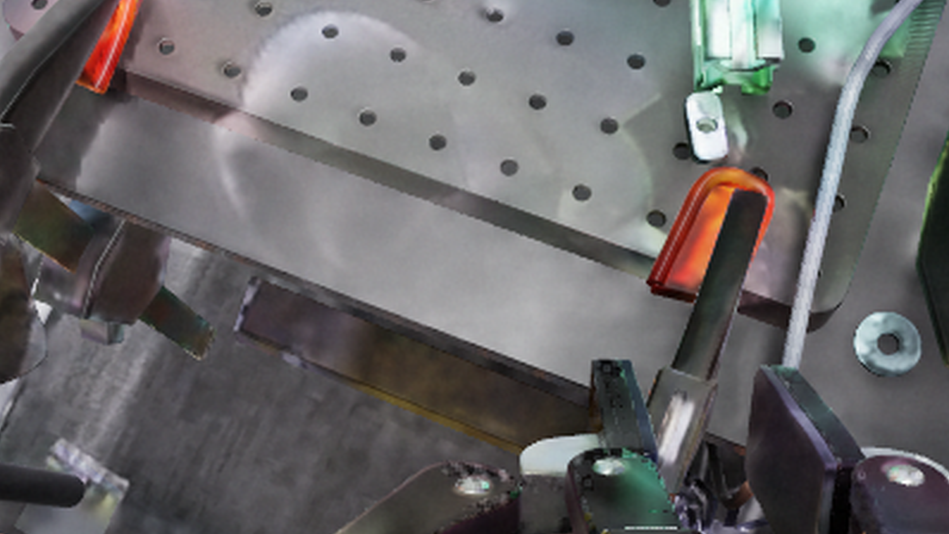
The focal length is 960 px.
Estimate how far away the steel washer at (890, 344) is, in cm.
30.5
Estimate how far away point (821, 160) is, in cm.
31.3
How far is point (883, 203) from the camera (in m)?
0.32
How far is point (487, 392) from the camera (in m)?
1.06
